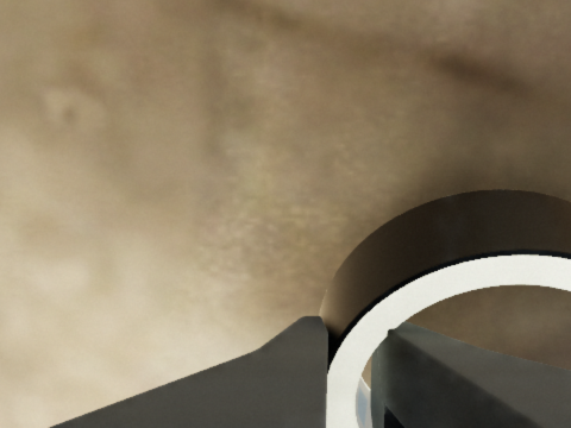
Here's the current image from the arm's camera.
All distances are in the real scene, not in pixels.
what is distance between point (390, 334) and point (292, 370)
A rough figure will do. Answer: ~0.03 m
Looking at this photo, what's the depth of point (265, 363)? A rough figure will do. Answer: ~0.07 m
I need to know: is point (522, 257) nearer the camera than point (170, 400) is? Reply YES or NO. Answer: NO
